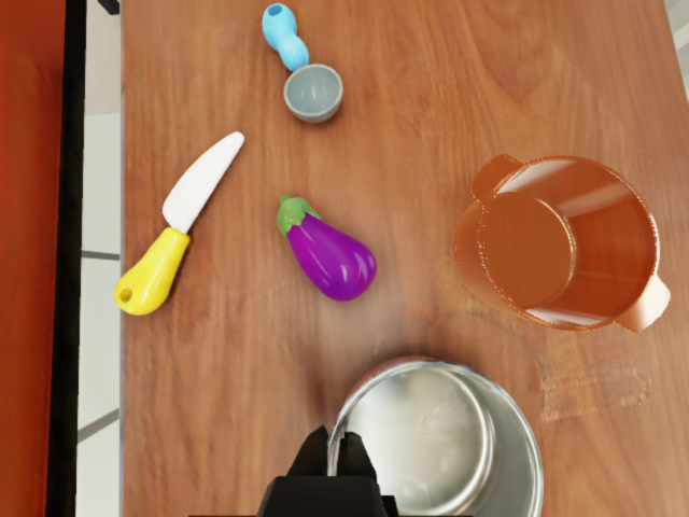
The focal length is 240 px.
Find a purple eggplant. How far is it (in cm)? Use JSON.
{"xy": [345, 275], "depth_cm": 13.1}
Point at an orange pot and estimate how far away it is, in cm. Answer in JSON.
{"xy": [547, 211], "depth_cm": 15.3}
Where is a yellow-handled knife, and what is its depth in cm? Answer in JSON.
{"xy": [129, 293], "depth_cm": 14.3}
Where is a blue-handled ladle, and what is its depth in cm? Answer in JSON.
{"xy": [313, 101], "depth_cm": 16.3}
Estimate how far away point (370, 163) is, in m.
0.160
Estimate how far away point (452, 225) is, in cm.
15.6
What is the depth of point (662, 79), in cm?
16.2
